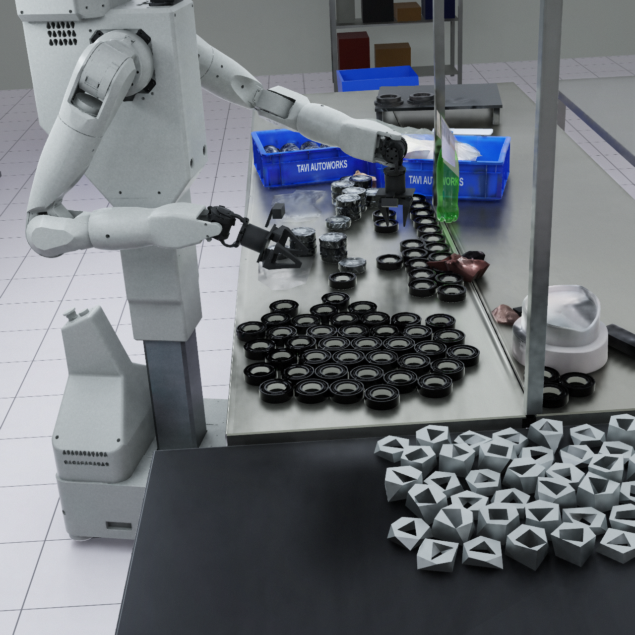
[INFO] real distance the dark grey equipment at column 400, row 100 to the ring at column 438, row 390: 2.24 meters
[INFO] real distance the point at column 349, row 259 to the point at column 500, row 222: 0.54 meters
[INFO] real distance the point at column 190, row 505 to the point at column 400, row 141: 1.33 meters
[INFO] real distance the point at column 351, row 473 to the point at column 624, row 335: 0.75 meters
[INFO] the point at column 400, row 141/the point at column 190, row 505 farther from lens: the point at column 400, row 141
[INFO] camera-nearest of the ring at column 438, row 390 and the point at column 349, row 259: the ring at column 438, row 390
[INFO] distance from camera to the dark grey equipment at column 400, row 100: 4.08 meters
